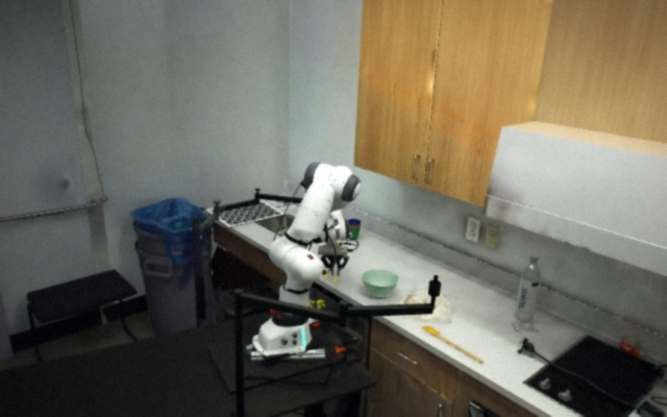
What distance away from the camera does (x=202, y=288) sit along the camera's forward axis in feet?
7.416

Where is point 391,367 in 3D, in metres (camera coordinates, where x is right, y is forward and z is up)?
(0.249, 2.256, -0.685)

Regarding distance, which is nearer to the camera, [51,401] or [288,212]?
[51,401]

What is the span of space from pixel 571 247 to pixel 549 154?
75.9 cm

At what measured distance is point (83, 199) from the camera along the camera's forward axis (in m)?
3.300

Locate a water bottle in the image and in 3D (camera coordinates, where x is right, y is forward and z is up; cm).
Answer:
(524, 302), at (79.3, 217.1, -39.1)

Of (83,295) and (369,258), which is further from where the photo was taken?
(83,295)

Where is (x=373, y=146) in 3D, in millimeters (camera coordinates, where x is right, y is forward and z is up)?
(188, 2453, 290)

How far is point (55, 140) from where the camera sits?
3098 mm

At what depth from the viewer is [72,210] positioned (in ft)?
10.436

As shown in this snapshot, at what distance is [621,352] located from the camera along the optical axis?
2011 mm

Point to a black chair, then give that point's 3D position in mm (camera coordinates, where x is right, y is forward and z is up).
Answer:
(120, 289), at (-1301, 3197, -493)

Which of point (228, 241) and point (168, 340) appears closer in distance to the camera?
point (168, 340)

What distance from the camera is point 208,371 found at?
1.887 meters

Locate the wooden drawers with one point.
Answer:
(446, 377)

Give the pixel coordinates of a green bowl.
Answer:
(370, 277)

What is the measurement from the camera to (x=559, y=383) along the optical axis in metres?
1.824

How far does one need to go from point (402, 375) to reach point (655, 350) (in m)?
0.969

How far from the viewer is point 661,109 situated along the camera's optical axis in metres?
1.526

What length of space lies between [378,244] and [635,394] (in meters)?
1.445

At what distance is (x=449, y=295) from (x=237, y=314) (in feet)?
3.946
